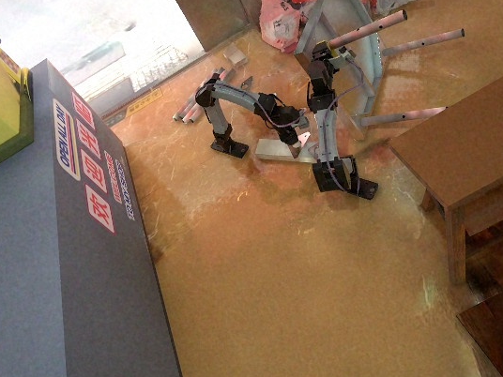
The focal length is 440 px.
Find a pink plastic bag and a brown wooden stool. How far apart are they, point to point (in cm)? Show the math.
Pink plastic bag: pixel (282, 25), depth: about 226.5 cm
Brown wooden stool: pixel (464, 136), depth: about 105.1 cm
Offset across the image: about 68.9 cm
Depth offset = 226.5 - 105.1 = 121.4 cm
Total distance = sqrt(offset across the image^2 + depth offset^2) = sqrt(68.9^2 + 121.4^2) = 139.6 cm
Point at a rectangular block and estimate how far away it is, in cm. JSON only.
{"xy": [228, 52], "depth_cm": 246.6}
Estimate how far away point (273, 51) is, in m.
2.364
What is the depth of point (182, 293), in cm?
172.7
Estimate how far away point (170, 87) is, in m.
2.584
